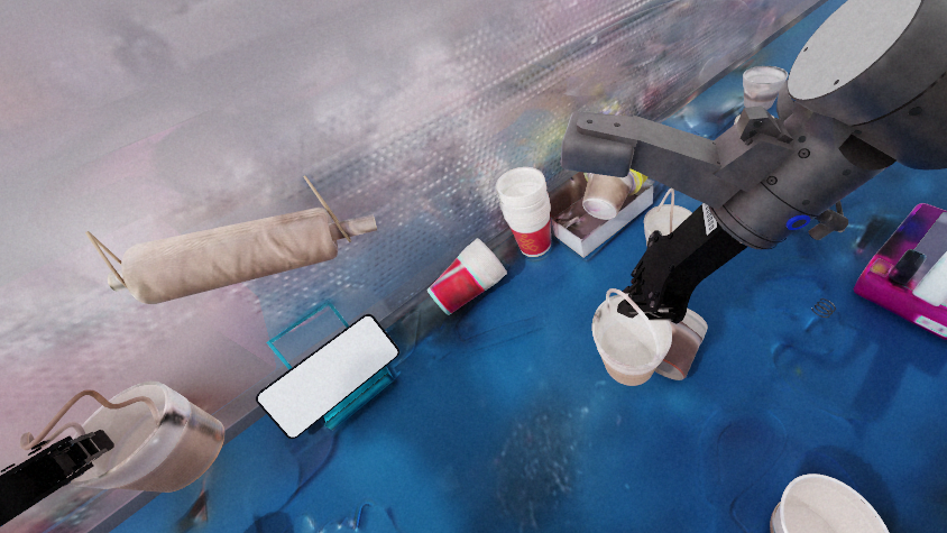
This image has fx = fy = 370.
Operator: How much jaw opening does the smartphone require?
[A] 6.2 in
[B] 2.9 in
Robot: B
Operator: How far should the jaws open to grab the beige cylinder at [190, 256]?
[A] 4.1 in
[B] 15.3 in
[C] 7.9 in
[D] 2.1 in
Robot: D
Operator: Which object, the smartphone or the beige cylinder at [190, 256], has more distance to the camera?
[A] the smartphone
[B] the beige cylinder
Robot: A
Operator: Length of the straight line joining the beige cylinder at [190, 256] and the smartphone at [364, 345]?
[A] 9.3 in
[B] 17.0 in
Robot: A
